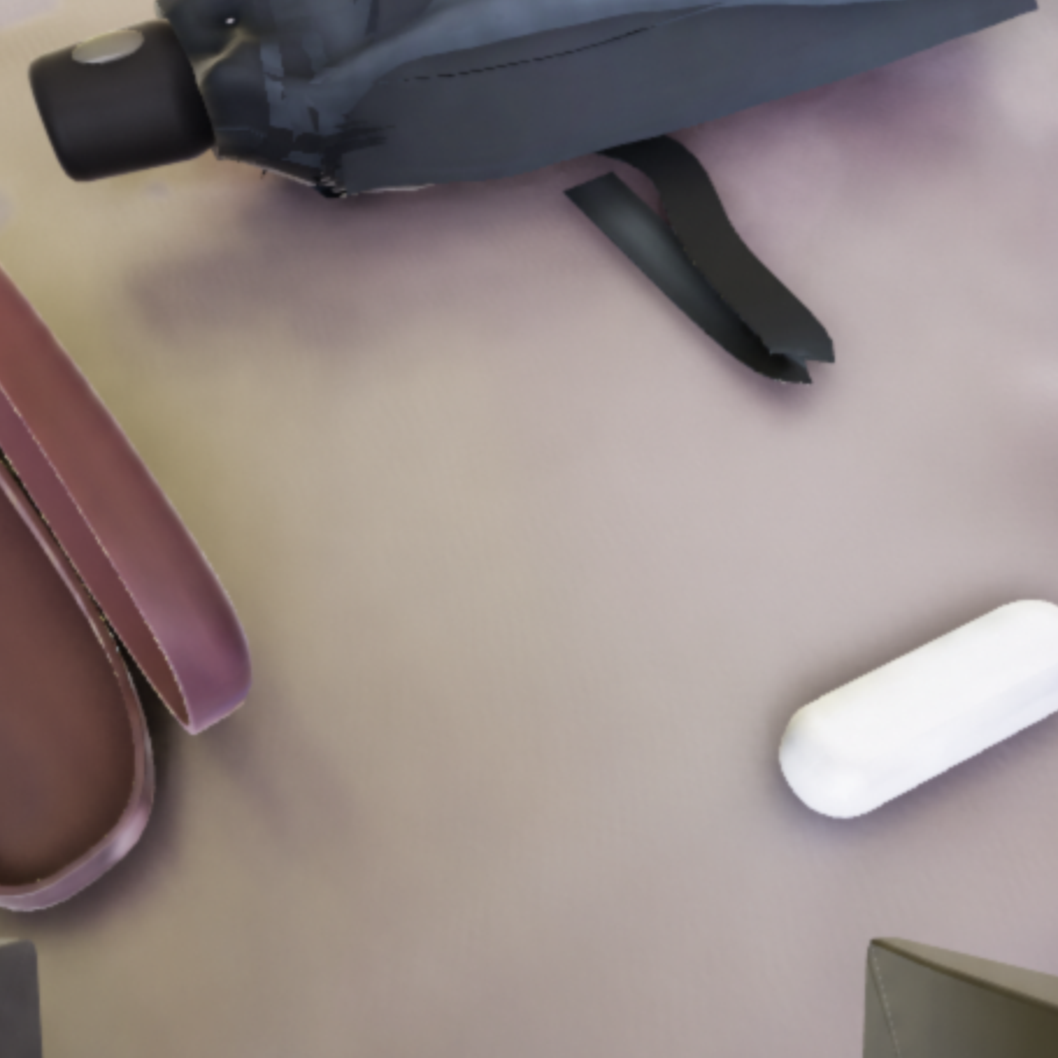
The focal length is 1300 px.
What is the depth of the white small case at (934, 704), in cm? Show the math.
Actual span ≈ 2.3 cm
Edges: (908, 653), (962, 760)
Span in pixels = √((962 - 908)² + (760 - 653)²) = 120 px
Distance = focal length × actual span / span in pixels = 1300 × 2.3 / 120 = 24.9 cm
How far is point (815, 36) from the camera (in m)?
0.347
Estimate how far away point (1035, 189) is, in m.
0.356
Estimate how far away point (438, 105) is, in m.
0.322
